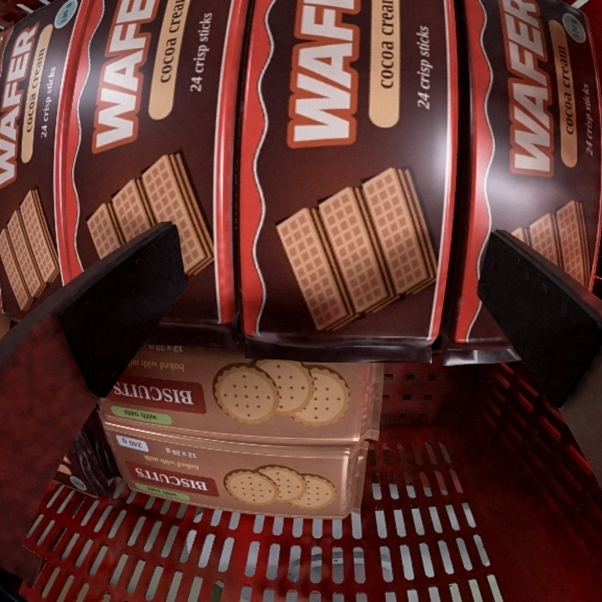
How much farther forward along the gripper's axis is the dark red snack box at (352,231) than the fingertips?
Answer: 27 mm
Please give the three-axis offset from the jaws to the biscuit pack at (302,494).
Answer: left by 24 mm, down by 188 mm, forward by 16 mm
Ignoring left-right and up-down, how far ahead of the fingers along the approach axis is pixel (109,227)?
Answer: 22 mm
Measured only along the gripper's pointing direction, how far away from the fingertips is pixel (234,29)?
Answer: 44 mm
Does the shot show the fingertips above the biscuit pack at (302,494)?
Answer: yes
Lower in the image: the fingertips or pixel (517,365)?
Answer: pixel (517,365)
